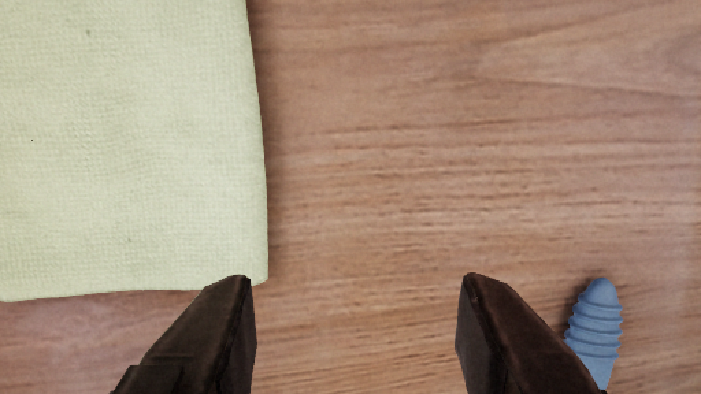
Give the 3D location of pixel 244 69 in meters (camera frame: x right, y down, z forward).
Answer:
(-0.036, -0.043, 0.165)

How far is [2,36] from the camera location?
158 mm

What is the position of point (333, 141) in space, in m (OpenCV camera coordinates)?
(-0.006, -0.021, 0.185)

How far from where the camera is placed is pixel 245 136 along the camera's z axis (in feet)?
0.566

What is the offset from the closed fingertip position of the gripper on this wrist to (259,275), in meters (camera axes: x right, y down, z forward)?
(-0.037, -0.001, 0.059)

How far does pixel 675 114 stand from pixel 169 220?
0.198 metres

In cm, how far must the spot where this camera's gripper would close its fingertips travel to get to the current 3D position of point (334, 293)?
7.4

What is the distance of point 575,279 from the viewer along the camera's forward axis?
0.694 ft

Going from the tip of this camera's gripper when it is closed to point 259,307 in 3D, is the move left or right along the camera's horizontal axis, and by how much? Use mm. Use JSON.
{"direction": "left", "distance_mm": 40}

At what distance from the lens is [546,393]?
88 mm

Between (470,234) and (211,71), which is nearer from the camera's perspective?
(211,71)

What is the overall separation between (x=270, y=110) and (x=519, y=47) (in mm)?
93

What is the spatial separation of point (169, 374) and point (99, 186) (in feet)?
0.356

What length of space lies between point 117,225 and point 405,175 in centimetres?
11.0

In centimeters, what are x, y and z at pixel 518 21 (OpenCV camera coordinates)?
(6.0, -6.3, 17.5)

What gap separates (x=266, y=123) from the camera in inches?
7.11

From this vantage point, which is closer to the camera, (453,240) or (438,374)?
(453,240)

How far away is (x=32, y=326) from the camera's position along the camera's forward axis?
0.660ft

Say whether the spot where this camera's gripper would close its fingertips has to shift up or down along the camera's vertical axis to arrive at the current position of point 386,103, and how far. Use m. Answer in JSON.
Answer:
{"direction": "up", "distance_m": 0.066}

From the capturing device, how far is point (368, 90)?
0.179 metres

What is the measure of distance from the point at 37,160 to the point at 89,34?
0.049 metres

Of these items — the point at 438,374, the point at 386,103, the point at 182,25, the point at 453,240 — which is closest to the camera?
the point at 182,25

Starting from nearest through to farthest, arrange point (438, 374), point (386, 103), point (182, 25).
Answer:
1. point (182, 25)
2. point (386, 103)
3. point (438, 374)

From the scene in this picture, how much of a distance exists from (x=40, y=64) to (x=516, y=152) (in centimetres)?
17.2

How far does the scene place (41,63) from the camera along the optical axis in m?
0.162

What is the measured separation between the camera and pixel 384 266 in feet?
0.666
